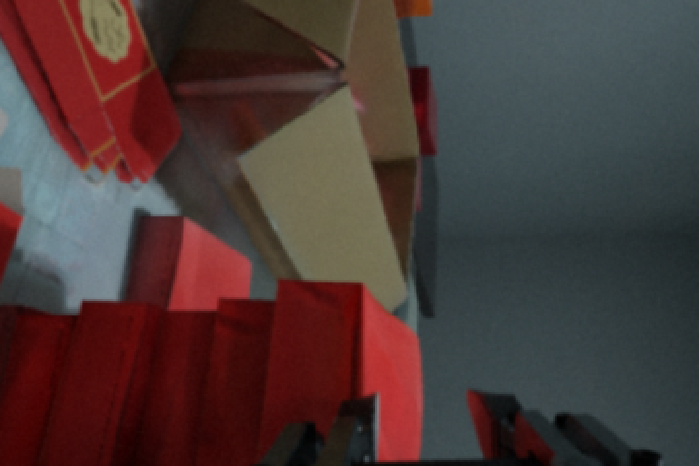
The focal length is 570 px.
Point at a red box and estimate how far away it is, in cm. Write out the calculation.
Pixel: (103, 360)
Opposite edges: (60, 384), (147, 401)
Span in the image = sqrt((147 - 60)**2 + (401 - 384)**2) = 89 px
Real span ~ 4.7 cm
Distance = focal length * real span / span in the image = 570 * 4.7 / 89 = 30.1 cm
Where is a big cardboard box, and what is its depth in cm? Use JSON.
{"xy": [334, 113], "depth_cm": 55.2}
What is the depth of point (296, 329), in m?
0.27
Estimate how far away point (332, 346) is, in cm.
26.3
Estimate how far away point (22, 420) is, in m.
0.32
